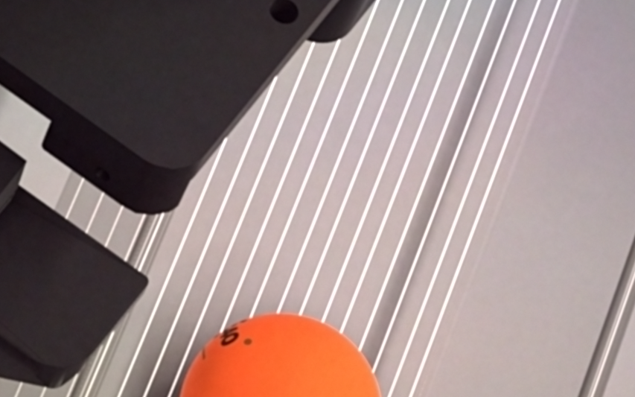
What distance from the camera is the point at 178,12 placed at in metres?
0.503

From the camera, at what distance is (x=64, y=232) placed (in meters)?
0.516

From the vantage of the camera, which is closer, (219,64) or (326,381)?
(219,64)

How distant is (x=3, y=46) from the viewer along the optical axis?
49.3 cm

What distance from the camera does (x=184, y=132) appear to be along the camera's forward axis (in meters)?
0.494

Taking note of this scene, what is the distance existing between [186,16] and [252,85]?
0.50 inches

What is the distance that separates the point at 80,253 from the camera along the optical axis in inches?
20.28

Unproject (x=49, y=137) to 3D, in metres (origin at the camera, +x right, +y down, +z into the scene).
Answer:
(-0.035, -0.008, 0.500)

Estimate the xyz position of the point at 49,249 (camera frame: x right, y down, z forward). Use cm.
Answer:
(-3.6, 0.7, 51.4)

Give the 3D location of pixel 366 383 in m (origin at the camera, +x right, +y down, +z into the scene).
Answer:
(0.010, 0.037, 0.761)

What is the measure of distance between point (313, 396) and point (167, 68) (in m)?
0.259

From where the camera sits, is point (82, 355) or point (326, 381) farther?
point (326, 381)

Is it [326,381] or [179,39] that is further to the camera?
[326,381]

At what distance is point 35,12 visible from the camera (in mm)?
497

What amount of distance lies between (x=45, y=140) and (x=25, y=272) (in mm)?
21

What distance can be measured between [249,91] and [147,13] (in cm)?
1.7

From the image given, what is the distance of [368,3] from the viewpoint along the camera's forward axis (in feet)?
1.783

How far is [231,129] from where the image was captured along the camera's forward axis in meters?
0.501

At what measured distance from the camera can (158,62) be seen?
1.635 feet

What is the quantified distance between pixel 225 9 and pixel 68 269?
41 millimetres

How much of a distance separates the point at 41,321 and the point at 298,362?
247mm
